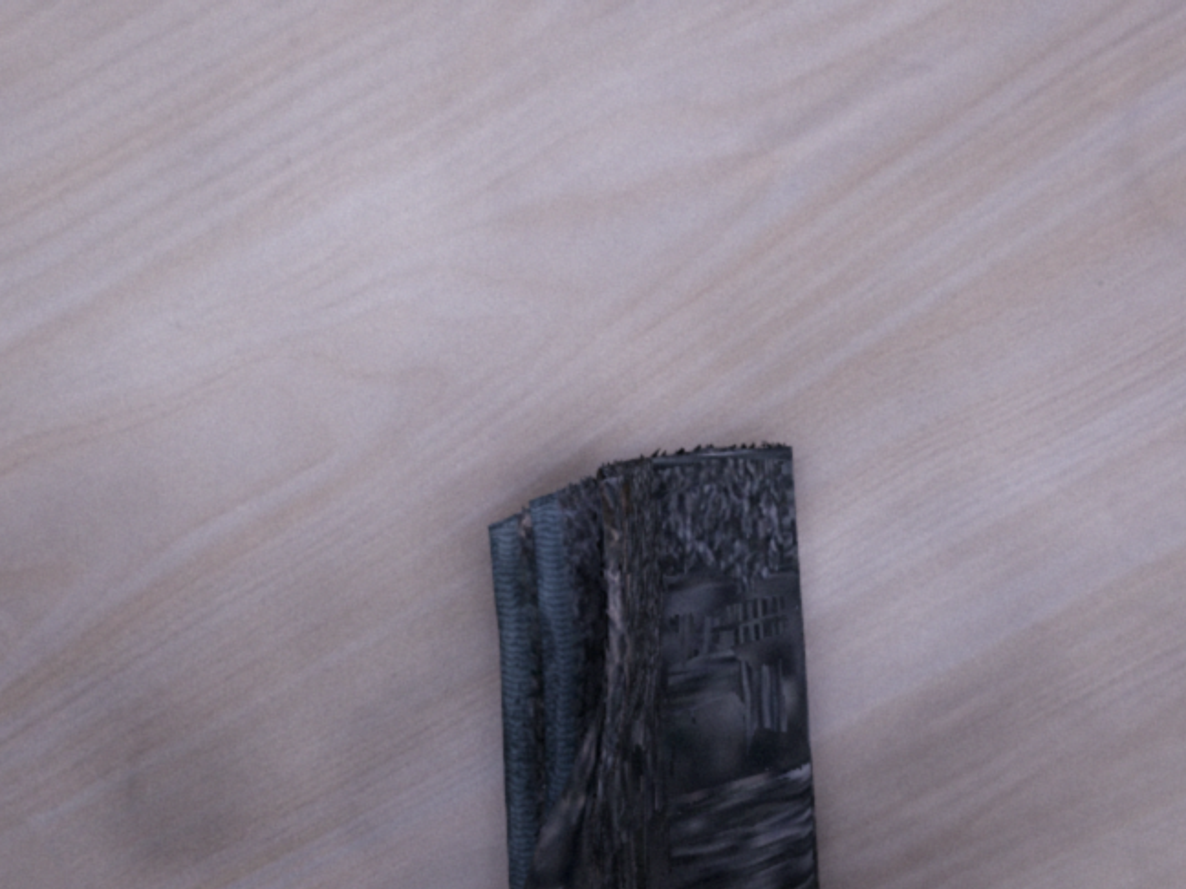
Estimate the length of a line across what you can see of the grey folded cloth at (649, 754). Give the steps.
Real span ≈ 7.4 cm
Edge pixels: (503, 763), (810, 745)
Span in the image = √((810 − 503)² + (763 − 745)²) = 308 px
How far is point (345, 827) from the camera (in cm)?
14.2
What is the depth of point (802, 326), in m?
0.13
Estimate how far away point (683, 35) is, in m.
0.13
